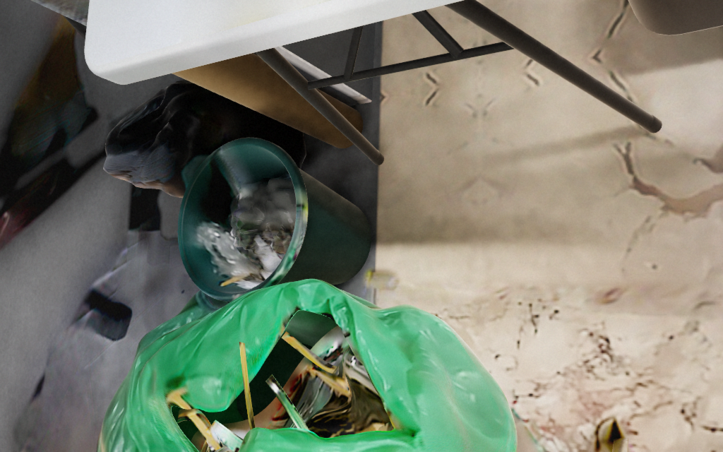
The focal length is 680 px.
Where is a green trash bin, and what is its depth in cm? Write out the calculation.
Position in the image: (253, 219)
Endpoints: (178, 229), (348, 201)
Apparent span = √((348 - 178)² + (229 - 201)²) = 172 px
Physical span ≈ 34.6 cm
Depth = focal length · physical span / apparent span = 680 · 34.6 / 172 = 136.8 cm
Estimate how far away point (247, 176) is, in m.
1.397
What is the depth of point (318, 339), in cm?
147.0
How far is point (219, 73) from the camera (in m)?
1.184
